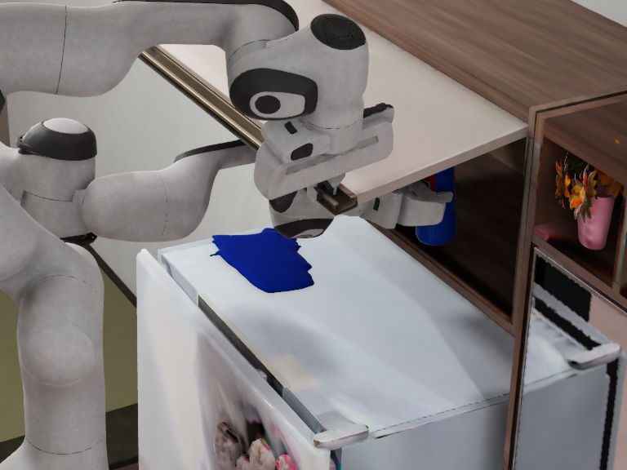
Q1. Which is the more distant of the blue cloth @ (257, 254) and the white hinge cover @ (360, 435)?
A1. The blue cloth

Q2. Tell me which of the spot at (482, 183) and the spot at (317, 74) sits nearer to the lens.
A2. The spot at (317, 74)

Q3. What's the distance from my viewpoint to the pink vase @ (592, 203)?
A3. 211 centimeters

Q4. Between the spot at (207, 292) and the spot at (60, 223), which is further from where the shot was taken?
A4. The spot at (207, 292)

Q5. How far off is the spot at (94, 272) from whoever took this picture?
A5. 210 centimeters

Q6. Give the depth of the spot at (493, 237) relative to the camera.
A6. 264 centimeters

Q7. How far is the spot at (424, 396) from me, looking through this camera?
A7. 254 centimeters

